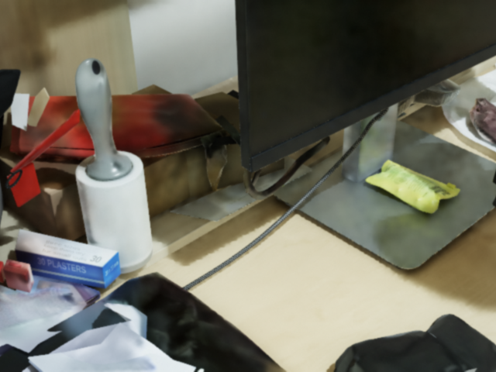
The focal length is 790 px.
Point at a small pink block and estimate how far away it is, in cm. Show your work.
Position in the image: (16, 270)
Edge pixels: (8, 287), (15, 261)
Apparent span = sqrt((15 - 8)^2 + (287 - 261)^2) = 27 px
Physical span ≈ 2.8 cm
Distance = focal length * physical span / apparent span = 790 * 2.8 / 27 = 81.9 cm
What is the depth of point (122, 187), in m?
0.763
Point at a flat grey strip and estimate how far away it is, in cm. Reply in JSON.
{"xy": [226, 205], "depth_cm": 91.8}
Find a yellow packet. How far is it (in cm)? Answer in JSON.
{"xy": [413, 187], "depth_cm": 92.5}
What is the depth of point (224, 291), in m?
0.820
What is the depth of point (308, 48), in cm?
69.0
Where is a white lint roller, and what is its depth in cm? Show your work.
Position in the image: (122, 225)
Edge pixels: (76, 169), (141, 161)
Apparent span = sqrt((141 - 76)^2 + (169 - 161)^2) = 65 px
Physical span ≈ 6.5 cm
Distance = focal length * physical span / apparent span = 790 * 6.5 / 65 = 79.0 cm
